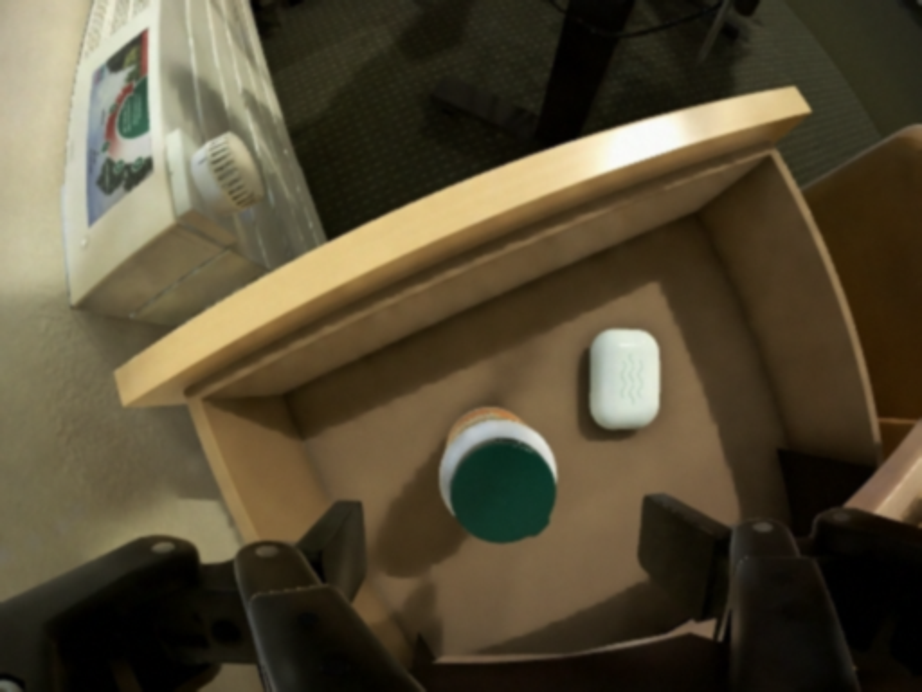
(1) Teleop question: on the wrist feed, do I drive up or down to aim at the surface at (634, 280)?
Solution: up
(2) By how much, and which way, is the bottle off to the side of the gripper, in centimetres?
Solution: 0.4 to the left
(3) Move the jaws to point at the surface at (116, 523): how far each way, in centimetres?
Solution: 24.2 to the left, then 6.1 down
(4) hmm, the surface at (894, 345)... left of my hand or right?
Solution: right
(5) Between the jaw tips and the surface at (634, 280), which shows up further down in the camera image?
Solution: the jaw tips
